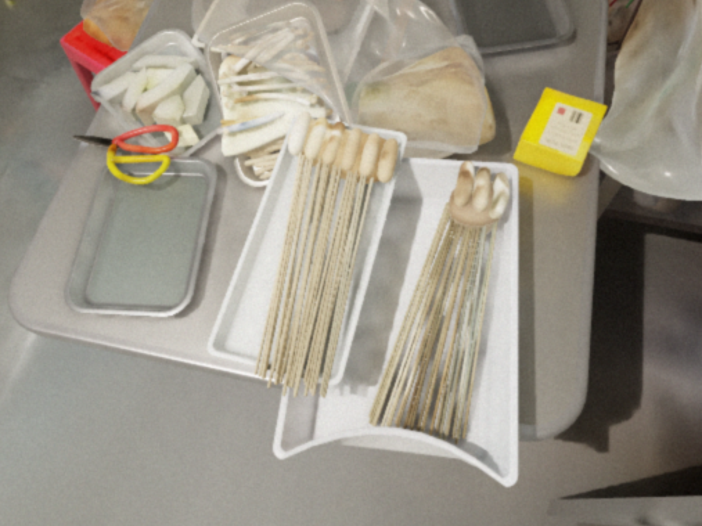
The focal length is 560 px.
Depth to the small empty tray located at (501, 13), please. Report lengths in mm. Leave out the unit.

918

What's the camera's distance to the yellow tissue pack located at (553, 133) (mm)? Leave out the unit.

765

Distance of the food skewers located at (467, 202) from the lens (mm)? Leave out the unit.

684

depth from camera for point (525, 197)
Report lengths in mm. Leave out the unit.

783

depth of the grey tray located at (115, 277)
Report lengths in mm. Leave out the unit.

790

Determine whether the scissors located at (101, 141) is located at a distance greater than 300 millimeters from the camera. Yes or no?

Yes

Quick check: how far is the grey tray located at (115, 277) from the small empty tray located at (501, 13) (mm)? Leave out the unit.

740

Tell me which of point (267, 105) and point (312, 445) sits nearer to the lens.

point (312, 445)

